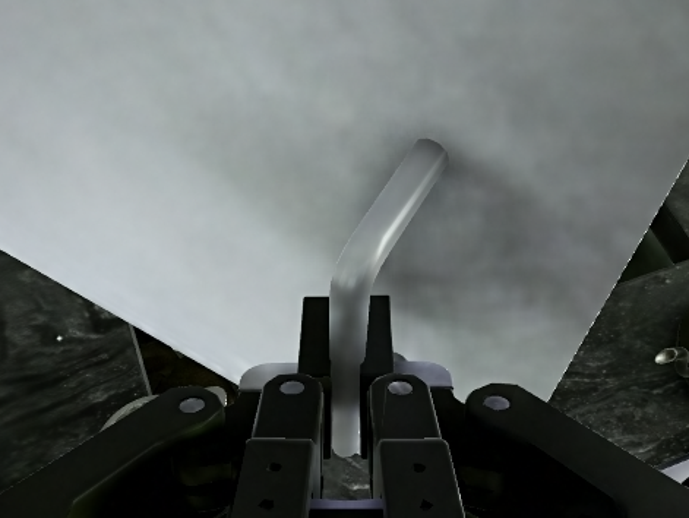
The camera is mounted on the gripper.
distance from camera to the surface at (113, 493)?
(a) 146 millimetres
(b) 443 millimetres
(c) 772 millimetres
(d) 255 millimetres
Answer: a
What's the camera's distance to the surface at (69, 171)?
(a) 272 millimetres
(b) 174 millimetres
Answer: a
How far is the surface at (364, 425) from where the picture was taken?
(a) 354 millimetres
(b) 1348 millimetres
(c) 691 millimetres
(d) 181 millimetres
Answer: d
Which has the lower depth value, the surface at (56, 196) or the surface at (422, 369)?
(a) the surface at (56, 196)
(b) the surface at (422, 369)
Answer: b
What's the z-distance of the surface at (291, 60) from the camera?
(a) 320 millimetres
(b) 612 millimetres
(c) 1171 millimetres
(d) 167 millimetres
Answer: d
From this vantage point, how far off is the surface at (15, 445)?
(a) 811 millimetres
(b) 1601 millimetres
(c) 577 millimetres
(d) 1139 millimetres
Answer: a
